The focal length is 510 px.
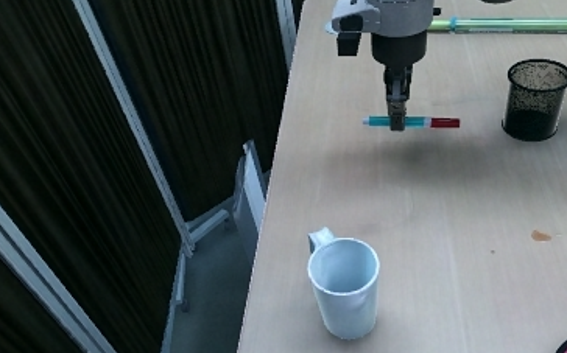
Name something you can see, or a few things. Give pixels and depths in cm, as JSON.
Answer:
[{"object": "light blue mug", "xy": [346, 263], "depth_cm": 59.3}, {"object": "black mesh pen holder", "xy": [542, 108], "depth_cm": 73.7}]

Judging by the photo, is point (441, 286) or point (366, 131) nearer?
point (441, 286)

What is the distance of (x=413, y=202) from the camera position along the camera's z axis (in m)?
0.730

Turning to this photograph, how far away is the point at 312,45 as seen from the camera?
1.123 metres

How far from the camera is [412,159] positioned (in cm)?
79.9

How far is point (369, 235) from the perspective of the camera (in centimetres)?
70.0

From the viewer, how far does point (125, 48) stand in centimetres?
110.5

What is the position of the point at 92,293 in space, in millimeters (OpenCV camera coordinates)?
(-339, 210, 914)

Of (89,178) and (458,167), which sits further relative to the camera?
(89,178)

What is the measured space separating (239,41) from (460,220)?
81.2cm

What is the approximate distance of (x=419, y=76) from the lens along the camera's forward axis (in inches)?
37.96

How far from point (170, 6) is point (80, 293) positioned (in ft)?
2.076

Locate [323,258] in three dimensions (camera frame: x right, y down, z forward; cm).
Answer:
(4.7, 9.5, 57.7)

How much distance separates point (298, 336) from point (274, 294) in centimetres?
7.0

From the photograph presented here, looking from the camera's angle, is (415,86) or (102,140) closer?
(415,86)

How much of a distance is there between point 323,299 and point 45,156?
53.3 cm

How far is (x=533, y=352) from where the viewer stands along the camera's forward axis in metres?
0.539

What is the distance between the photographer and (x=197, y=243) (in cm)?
157.6
